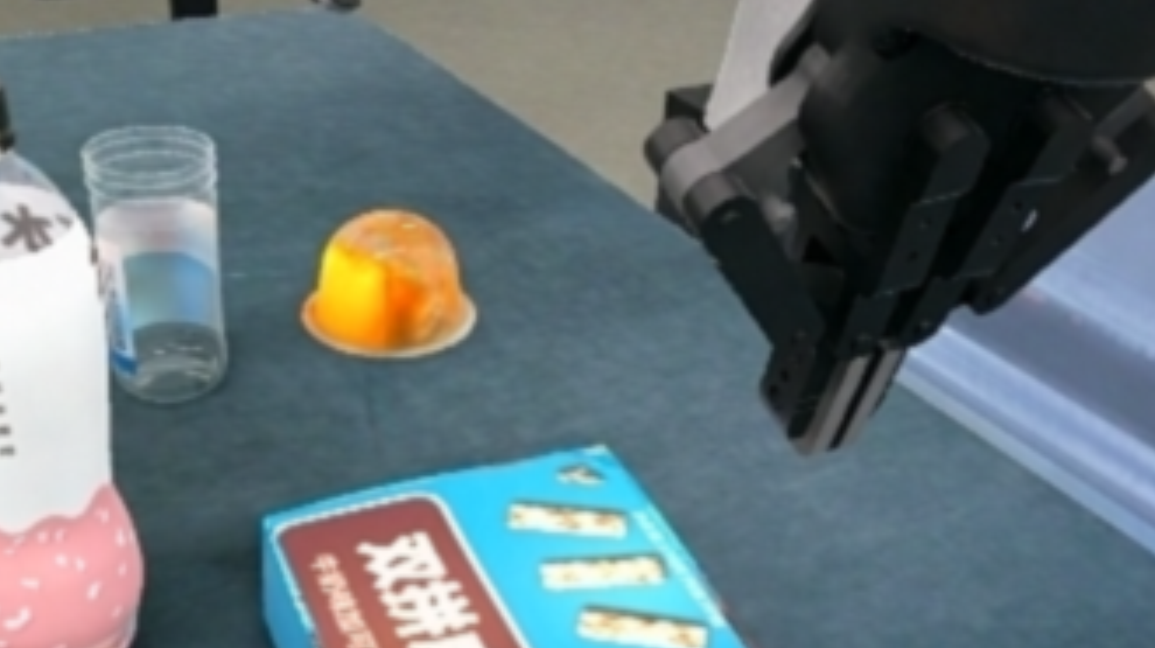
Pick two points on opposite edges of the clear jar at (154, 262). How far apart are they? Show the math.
Real size ~ 12.5 cm
Endpoints: (147, 126), (162, 402)
Size in pixels = sqrt((162 - 147)**2 + (402 - 126)**2) = 276 px
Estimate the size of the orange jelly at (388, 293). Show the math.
Real size ~ 7.5 cm
Endpoints: (388, 211), (388, 357)
Size in pixels = 357 - 211 = 146 px
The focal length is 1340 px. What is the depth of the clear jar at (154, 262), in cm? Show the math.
Distance = focal length * real size / size in pixels = 1340 * 12.5 / 276 = 60.7 cm
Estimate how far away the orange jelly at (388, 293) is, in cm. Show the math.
Distance = focal length * real size / size in pixels = 1340 * 7.5 / 146 = 68.8 cm
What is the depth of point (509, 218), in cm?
81.6
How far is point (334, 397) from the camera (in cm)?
63.7
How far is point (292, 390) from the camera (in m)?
0.640
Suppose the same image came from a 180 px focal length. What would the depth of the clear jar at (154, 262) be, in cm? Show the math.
Distance = focal length * real size / size in pixels = 180 * 12.5 / 276 = 8.2 cm
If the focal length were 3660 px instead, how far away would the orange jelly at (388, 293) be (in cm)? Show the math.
Distance = focal length * real size / size in pixels = 3660 * 7.5 / 146 = 188.0 cm
